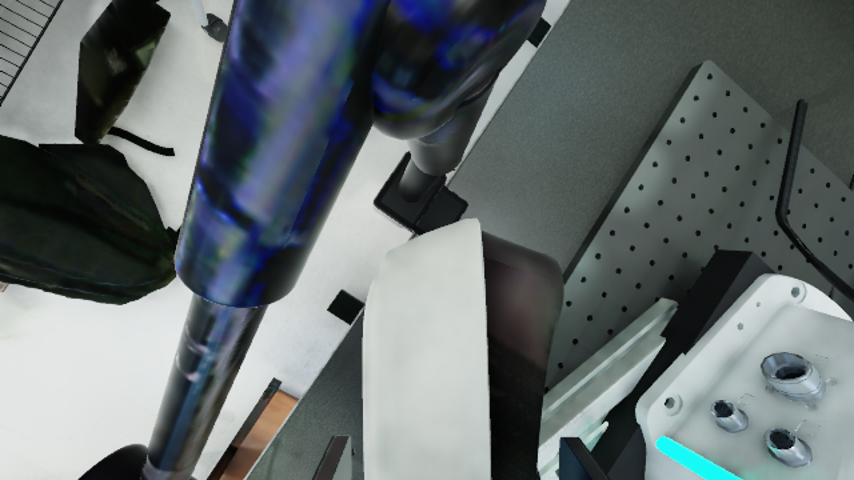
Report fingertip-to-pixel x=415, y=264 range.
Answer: 81 mm.
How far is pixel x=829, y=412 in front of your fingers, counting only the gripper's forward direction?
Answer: 34 mm.
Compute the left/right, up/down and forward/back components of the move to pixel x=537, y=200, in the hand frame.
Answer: Right by 88 mm; up by 123 mm; forward by 151 mm.
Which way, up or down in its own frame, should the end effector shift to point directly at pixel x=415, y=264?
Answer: Up.
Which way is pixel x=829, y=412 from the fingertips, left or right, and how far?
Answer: Right by 214 mm.
